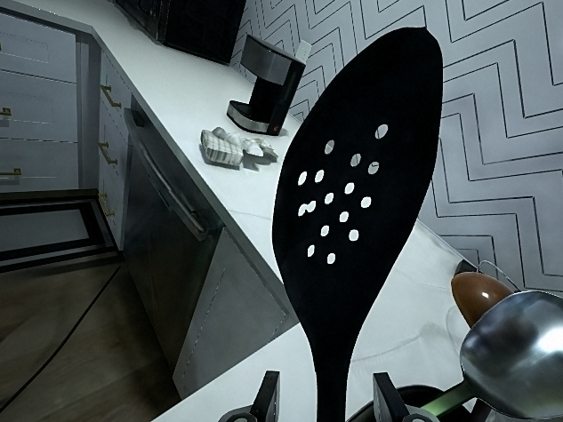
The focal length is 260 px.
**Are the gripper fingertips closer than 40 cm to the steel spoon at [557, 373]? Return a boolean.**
True

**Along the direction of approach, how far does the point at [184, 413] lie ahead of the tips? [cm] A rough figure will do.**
12

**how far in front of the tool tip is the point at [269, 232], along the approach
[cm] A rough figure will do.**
36

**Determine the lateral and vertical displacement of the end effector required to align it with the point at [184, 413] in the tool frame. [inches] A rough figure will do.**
left 5, down 3

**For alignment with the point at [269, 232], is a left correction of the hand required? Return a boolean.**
True

